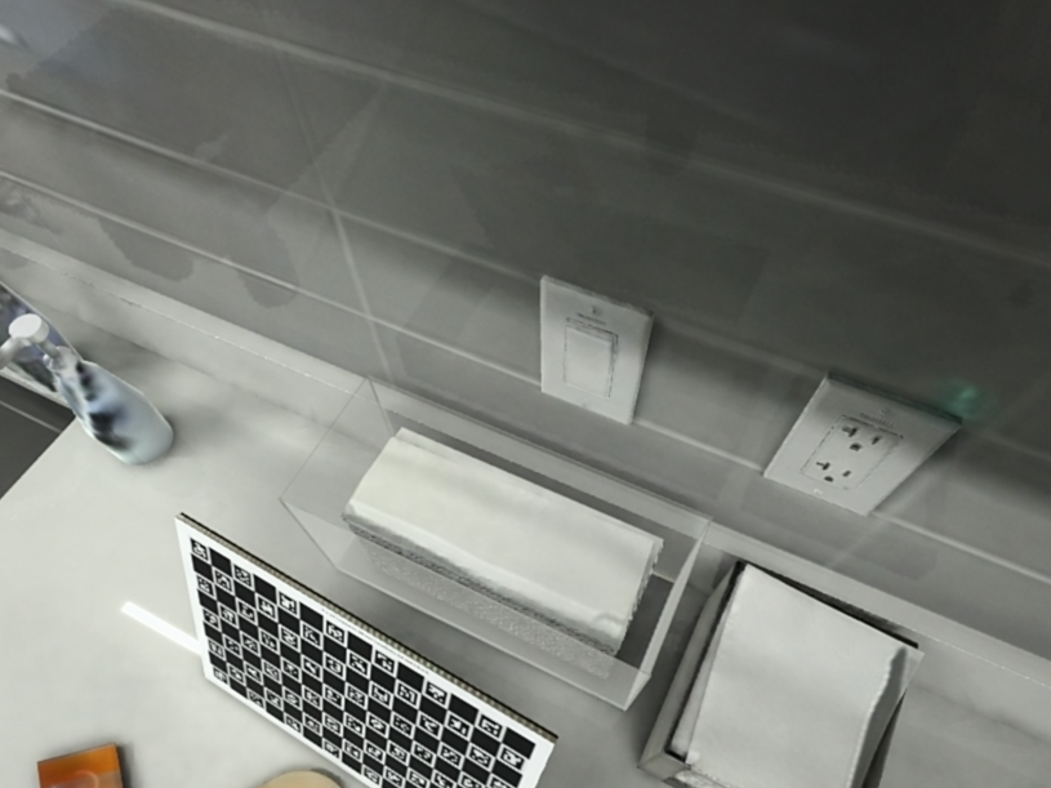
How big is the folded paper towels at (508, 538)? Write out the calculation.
Actual size ≈ 23.7 cm
Edges: (364, 475), (636, 594)
Size in pixels = √((636 − 364)² + (594 − 475)²) = 297 px
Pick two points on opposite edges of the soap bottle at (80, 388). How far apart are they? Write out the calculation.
Actual size ≈ 18.6 cm
Edges: (10, 337), (166, 451)
Size in pixels = √((166 − 10)² + (451 − 337)²) = 193 px
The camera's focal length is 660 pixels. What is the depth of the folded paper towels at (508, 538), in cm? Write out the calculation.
Distance = focal length × actual size / size in pixels = 660 × 23.7 / 297 = 52.7 cm
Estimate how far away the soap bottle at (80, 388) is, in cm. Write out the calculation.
Distance = focal length × actual size / size in pixels = 660 × 18.6 / 193 = 63.6 cm
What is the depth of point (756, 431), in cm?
42.8
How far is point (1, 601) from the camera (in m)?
0.642
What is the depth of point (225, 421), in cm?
73.2
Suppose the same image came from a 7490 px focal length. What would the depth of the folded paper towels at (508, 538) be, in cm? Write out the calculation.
Distance = focal length × actual size / size in pixels = 7490 × 23.7 / 297 = 597.7 cm
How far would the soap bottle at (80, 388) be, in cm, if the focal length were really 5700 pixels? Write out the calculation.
Distance = focal length × actual size / size in pixels = 5700 × 18.6 / 193 = 549.3 cm
